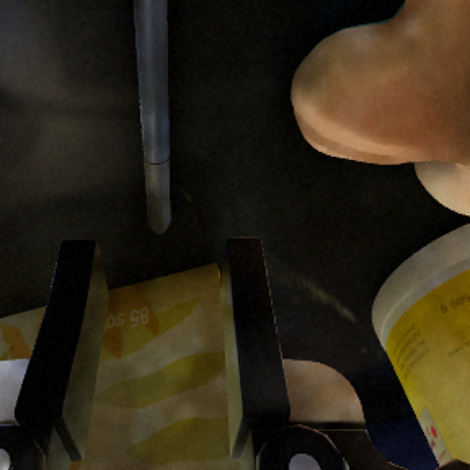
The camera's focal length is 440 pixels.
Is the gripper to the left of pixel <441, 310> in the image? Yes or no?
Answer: yes
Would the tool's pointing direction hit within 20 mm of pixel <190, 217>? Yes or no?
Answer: no
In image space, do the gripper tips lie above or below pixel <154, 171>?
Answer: below
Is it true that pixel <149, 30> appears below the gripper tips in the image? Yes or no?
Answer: no
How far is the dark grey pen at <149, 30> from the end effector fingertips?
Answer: 60 mm
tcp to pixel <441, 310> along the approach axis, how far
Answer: 39 mm
